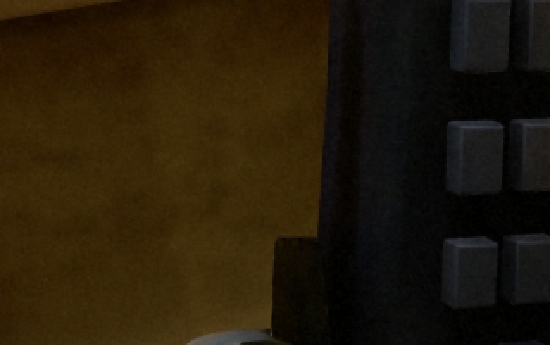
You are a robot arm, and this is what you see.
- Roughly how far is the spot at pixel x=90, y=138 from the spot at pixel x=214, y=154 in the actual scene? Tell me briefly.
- ~4.3 cm
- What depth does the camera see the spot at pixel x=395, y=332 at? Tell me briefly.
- Maybe 15.5 cm.
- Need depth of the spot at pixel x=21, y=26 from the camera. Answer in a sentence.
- It's roughly 35.5 cm from the lens.
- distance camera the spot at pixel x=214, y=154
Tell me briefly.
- Estimated at 37.1 cm.
